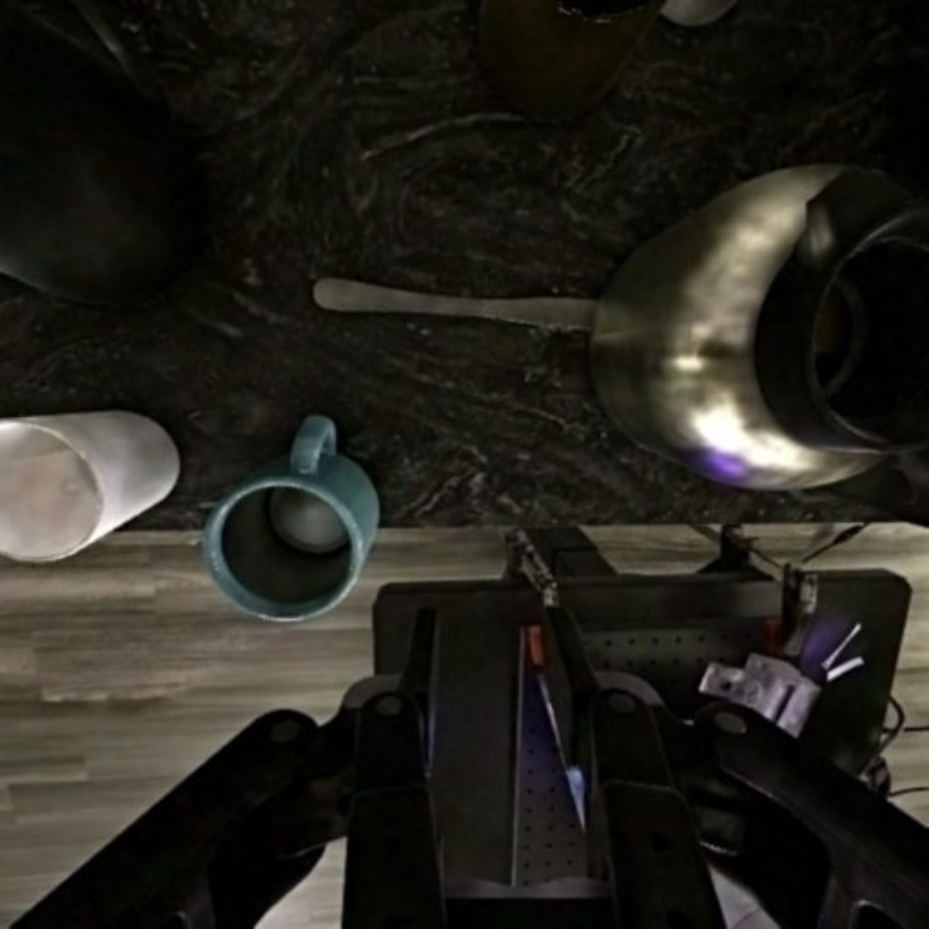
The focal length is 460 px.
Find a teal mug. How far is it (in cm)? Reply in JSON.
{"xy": [318, 508], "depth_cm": 32.1}
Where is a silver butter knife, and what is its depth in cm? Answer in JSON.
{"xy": [385, 300], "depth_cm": 29.9}
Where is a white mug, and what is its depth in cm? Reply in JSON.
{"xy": [75, 494], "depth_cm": 29.2}
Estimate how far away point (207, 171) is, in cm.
28.0
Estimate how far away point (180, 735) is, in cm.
133.3
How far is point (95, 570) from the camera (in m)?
1.217
